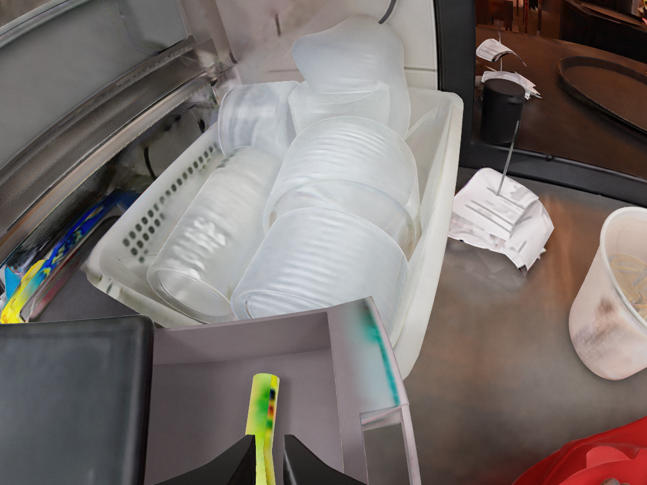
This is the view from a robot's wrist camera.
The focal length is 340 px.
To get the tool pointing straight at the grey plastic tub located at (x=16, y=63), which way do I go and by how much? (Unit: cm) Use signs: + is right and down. -25.0, -23.0
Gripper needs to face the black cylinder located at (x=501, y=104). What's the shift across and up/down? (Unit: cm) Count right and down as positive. 28.2, -22.7
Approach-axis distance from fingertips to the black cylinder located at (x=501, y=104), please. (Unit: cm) 24.8
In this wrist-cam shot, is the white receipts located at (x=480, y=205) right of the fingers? Yep
